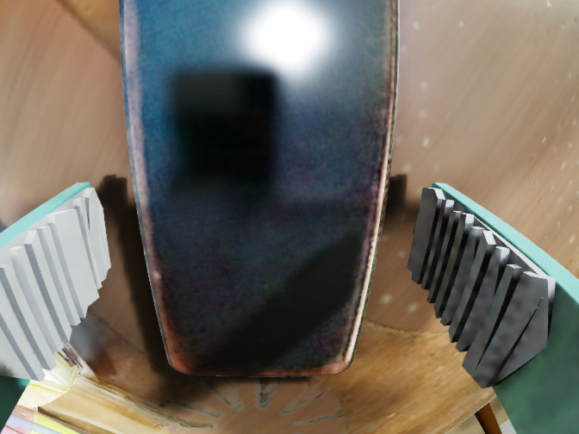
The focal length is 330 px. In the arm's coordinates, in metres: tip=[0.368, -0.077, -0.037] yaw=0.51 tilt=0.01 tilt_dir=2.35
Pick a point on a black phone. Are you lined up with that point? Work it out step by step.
Black phone: pixel (279, 52)
Spot straight below the gripper: (261, 205)
Gap right in the picture ~ 0.005 m
Gap up in the picture ~ 0.041 m
Picture right, in the arm's axes = (cos(yaw), sin(yaw)) = (cos(0.51), sin(0.51)) = (0.873, 0.488)
Picture up, in the arm's axes = (-sin(yaw), cos(yaw)) = (-0.488, 0.873)
Move = gap right * picture right + gap up * picture up = 0.005 * (0.873, 0.488) + 0.041 * (-0.488, 0.873) = (-0.016, 0.038) m
New position = tip + move = (0.368, -0.077) + (-0.016, 0.038) = (0.352, -0.039) m
Length of the move = sqrt((-0.016)**2 + 0.038**2) = 0.041 m
Lined up (within 0.02 m)? 0.041 >= 0.02, so no
